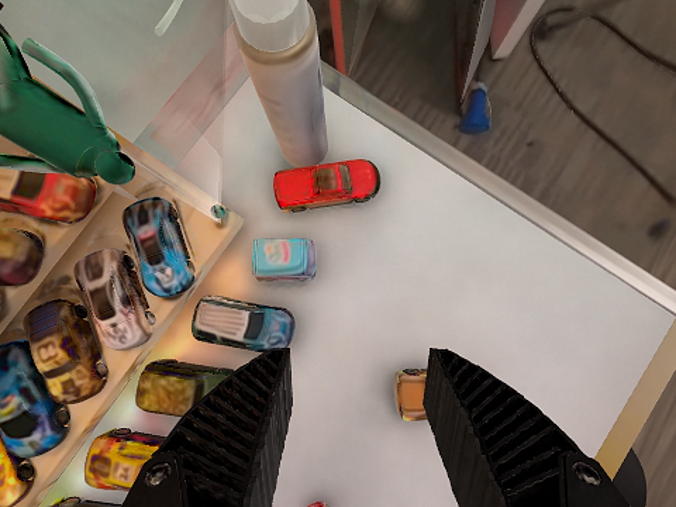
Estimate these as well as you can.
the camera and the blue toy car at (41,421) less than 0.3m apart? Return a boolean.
true
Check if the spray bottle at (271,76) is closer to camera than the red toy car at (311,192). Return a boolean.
true
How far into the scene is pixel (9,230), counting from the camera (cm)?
Looks like 16.9cm.
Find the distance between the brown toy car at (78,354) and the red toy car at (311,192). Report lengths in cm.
Looks like 17.4cm.
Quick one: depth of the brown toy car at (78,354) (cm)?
Approximately 19.7cm.
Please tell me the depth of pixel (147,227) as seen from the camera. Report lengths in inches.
The depth is 7.9in.
